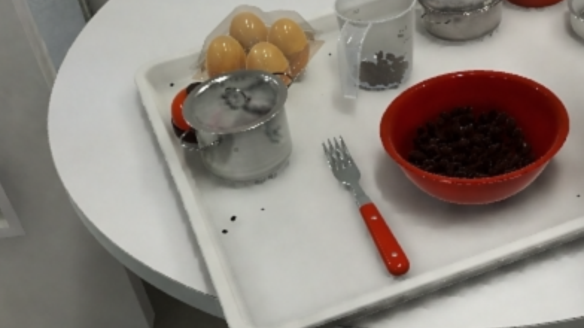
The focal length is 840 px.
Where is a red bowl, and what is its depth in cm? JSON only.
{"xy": [437, 96], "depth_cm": 79.0}
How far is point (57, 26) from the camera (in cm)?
152.5
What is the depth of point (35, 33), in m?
1.237
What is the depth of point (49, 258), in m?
1.515
